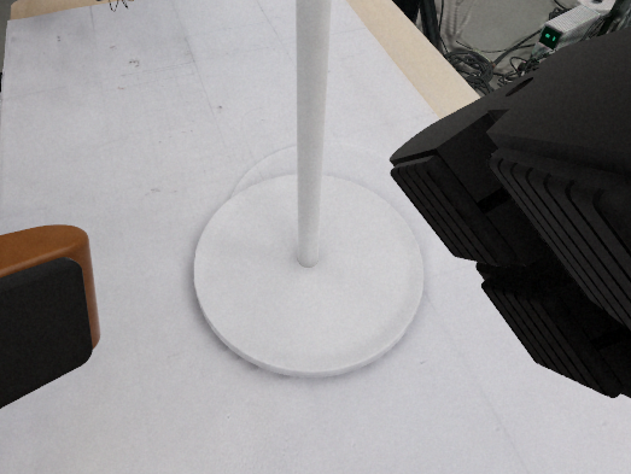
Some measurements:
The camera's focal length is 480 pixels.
distance from camera to the white hanging stand at (327, 256): 44 cm
pixel (123, 62) distance to camera: 62 cm
foreground pick, pixel (130, 433) vs pixel (590, 239): pixel (590, 239)
extra depth of pixel (561, 16) over pixel (165, 58): 98 cm
camera depth of pixel (362, 291): 43 cm
lens-to-pixel (501, 321) distance: 43 cm
